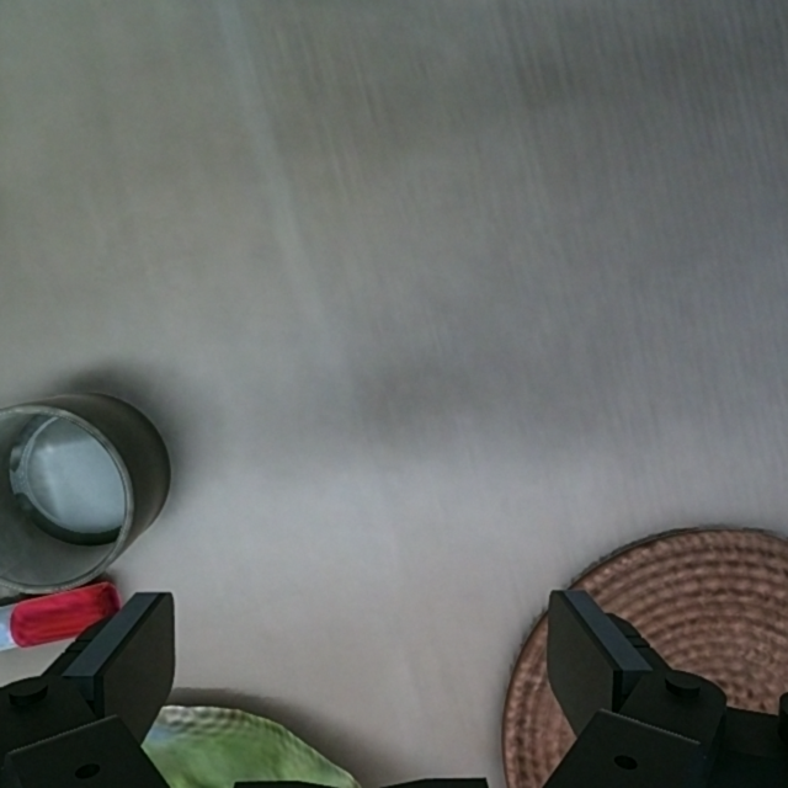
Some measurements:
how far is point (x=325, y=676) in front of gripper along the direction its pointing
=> 9.8 centimetres
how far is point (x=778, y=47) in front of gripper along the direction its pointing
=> 9.0 centimetres
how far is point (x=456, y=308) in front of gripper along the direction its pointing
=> 9.4 centimetres
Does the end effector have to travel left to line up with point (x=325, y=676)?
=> yes
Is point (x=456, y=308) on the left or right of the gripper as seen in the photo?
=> right
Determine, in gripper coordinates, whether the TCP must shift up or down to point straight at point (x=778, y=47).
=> up
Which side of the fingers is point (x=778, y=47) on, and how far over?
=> 14.3 centimetres right
